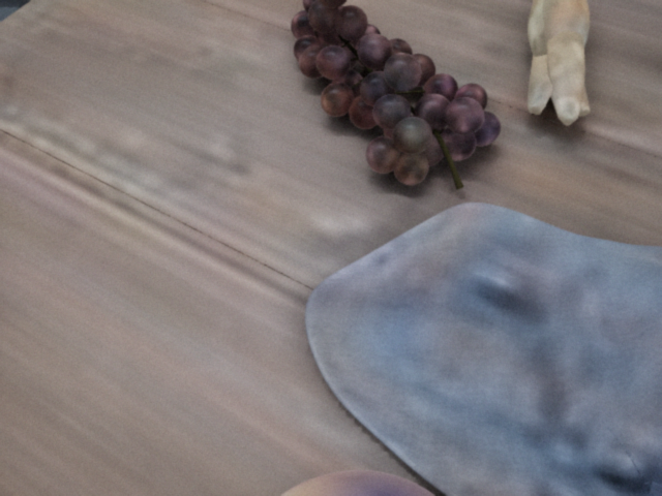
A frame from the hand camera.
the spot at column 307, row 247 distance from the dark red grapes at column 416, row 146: 7 cm
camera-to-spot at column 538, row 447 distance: 21 cm
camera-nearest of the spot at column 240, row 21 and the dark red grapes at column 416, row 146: the dark red grapes at column 416, row 146
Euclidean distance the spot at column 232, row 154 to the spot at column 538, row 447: 20 cm
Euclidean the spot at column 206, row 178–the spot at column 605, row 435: 21 cm
